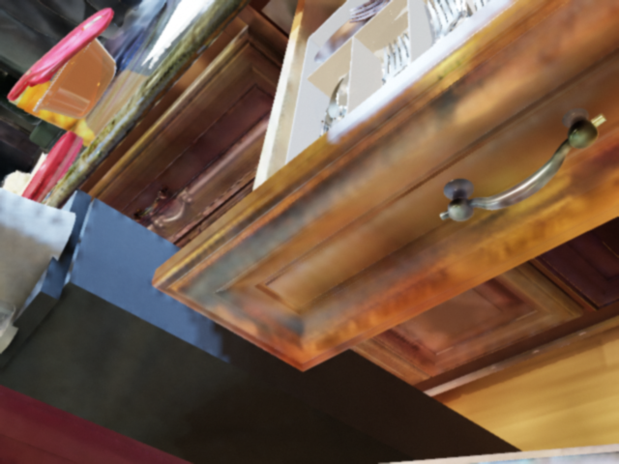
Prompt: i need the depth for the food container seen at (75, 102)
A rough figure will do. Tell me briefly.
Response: 43 inches, roughly.

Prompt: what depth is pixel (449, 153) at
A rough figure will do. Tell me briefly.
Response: I'd say 14 inches.

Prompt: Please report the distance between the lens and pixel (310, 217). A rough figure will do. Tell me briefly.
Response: I'd estimate 15 inches.

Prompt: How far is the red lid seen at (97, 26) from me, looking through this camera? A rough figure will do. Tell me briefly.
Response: About 41 inches from the camera.

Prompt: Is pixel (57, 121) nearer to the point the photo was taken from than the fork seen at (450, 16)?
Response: no

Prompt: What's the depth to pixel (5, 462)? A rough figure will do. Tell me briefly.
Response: Roughly 49 inches from the viewpoint.

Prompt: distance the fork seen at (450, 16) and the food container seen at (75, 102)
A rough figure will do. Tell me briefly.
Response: It's about 31 inches.

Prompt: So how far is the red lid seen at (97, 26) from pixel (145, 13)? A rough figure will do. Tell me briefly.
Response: Straight line: 5 inches.

